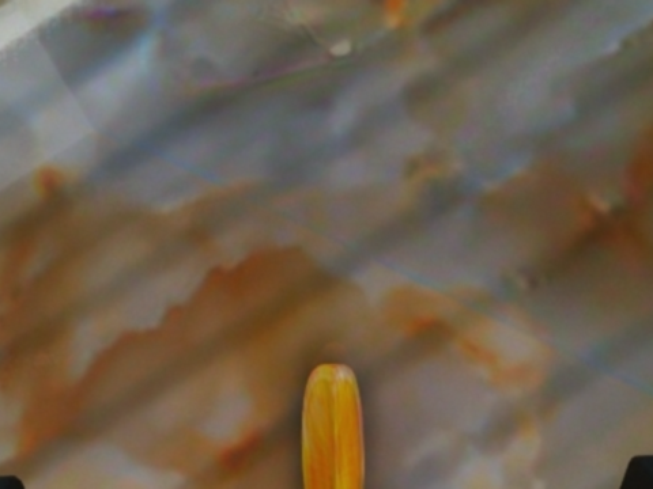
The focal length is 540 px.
### For my depth test, please say which of the point at [128, 473] and the orange wedge at pixel [327, 416] is the farther object.
The point at [128, 473]

### Report the depth value at the point at [539, 231]. Round it.
20 cm

### Now find how far the point at [573, 220] is from the orange wedge at pixel [327, 416]. Round it.
12 cm

### Distance from the point at [539, 231] to the point at [463, 173]? Round it.
4 cm

### From this vantage point, how far off is the point at [600, 280]? Round it.
20 cm

### depth of the point at [487, 486]
Round it.
20 cm

### What's the 3D distance the point at [487, 486] to the point at [128, 473]? Round it.
13 cm

### Can you tell how far the point at [463, 173] is from the camera? Round it.
20 cm

